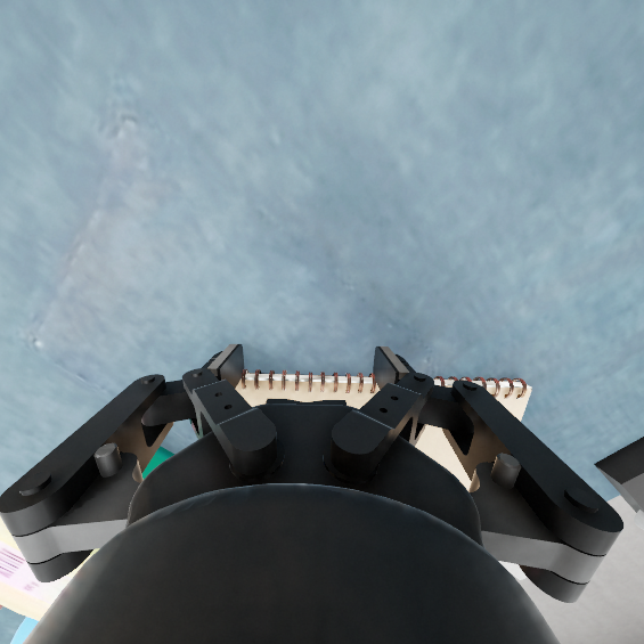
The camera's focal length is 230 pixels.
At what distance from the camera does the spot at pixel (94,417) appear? 67 mm
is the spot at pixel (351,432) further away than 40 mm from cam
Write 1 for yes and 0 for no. 1
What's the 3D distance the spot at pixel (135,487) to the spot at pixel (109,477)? 10 mm
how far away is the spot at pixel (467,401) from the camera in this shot 88 mm
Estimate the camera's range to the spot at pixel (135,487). 53 mm
